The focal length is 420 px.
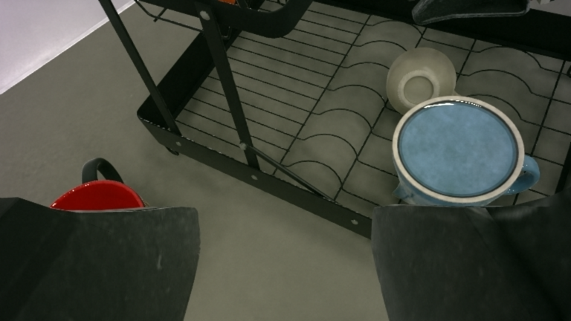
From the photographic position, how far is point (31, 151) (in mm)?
548

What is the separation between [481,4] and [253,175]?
0.239 meters

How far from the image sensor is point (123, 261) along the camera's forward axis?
0.064m

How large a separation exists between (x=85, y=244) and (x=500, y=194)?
30.7 centimetres

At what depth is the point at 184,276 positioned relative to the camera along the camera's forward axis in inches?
3.88

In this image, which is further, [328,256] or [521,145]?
[328,256]

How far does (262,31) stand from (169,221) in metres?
0.171

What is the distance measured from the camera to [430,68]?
39.0cm

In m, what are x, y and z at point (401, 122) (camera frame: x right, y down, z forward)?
(0.093, -0.030, 0.339)

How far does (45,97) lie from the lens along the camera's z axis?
593mm

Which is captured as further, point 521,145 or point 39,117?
point 39,117

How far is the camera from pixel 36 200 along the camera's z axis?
1.668 feet

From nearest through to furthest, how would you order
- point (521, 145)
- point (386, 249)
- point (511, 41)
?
point (386, 249)
point (521, 145)
point (511, 41)

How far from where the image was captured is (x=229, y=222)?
17.64 inches

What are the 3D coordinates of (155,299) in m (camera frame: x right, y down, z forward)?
(-0.024, 0.026, 0.079)

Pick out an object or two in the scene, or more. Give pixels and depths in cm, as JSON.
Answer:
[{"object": "black dish rack", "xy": [178, 92], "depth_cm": 49.2}]

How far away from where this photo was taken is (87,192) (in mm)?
375

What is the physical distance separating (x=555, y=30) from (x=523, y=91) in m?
0.067
